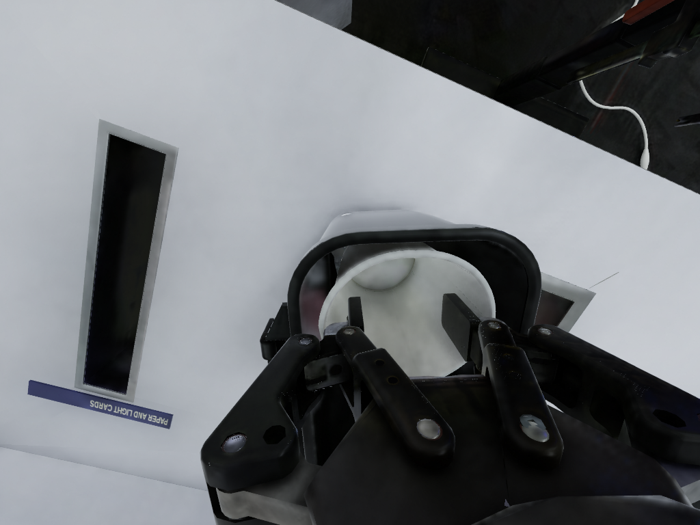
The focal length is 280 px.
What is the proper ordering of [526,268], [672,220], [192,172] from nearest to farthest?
1. [526,268]
2. [192,172]
3. [672,220]

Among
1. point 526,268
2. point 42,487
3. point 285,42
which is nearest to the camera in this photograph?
point 526,268

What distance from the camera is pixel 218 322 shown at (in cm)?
32.8

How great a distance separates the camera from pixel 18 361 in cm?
33.8

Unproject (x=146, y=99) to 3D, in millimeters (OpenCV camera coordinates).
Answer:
(-183, -146, 254)

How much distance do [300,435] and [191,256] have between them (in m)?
0.221

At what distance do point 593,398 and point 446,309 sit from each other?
73 millimetres

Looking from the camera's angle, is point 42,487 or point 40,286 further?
point 42,487

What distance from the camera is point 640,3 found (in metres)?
0.396

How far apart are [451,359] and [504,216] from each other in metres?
0.197

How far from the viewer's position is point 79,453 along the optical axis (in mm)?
387

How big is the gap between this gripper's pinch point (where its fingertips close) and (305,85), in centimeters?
21.4

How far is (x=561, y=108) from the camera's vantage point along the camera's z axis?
95.7cm

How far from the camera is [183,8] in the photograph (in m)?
0.233

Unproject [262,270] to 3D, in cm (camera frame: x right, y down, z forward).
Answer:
(-9.6, 0.9, 30.8)

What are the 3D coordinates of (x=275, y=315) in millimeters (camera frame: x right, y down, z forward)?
(-87, 61, 326)

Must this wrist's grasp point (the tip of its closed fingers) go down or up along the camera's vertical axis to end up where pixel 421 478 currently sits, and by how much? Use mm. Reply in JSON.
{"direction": "down", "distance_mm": 22}

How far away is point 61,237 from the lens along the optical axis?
0.291 m

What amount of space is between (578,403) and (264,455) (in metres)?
0.109

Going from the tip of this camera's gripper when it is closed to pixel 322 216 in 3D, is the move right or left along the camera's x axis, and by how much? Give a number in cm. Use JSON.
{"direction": "left", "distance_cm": 5.9}

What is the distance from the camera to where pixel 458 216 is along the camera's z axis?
0.295 meters

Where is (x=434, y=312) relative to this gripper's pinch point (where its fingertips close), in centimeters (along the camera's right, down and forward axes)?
(2.9, 0.8, 2.6)

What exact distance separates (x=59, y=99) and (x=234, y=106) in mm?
154

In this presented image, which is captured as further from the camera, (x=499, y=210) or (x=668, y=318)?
(x=668, y=318)

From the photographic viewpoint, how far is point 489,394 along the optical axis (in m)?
0.087

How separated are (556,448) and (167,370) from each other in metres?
0.403

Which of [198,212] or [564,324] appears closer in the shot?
[198,212]
